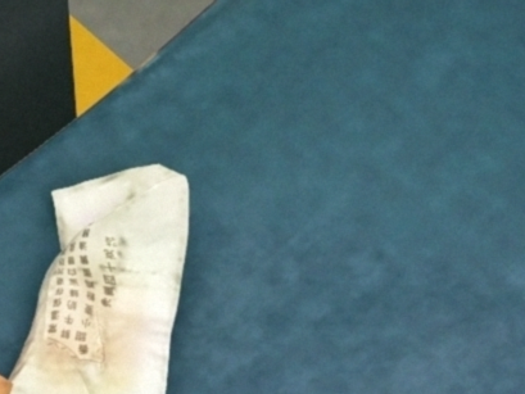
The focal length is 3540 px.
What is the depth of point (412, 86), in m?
1.554
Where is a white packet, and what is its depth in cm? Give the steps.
Pixel: (131, 250)
Edges: (40, 289), (176, 309)
Apparent span = √((176 - 40)² + (309 - 289)²) = 137 px
Actual span ≈ 5.8 cm
Depth = focal length · actual span / apparent span = 3540 · 5.8 / 137 = 149.9 cm
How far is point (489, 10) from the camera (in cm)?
157.4
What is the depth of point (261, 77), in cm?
155.5
